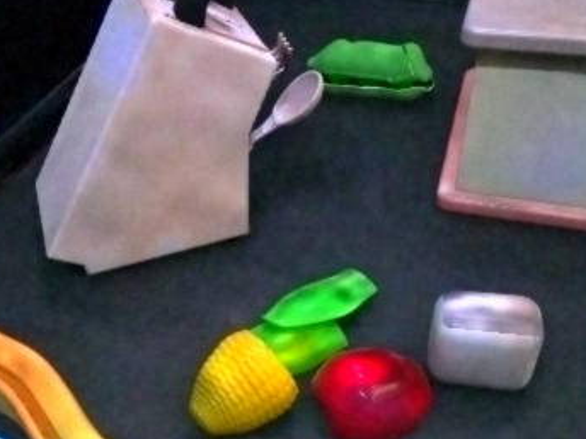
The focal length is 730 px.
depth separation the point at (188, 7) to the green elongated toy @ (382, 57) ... 18 centimetres.
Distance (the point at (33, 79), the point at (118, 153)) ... 19 centimetres.
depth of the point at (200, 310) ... 37 centimetres.
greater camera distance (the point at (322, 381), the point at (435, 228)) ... The point at (435, 228).
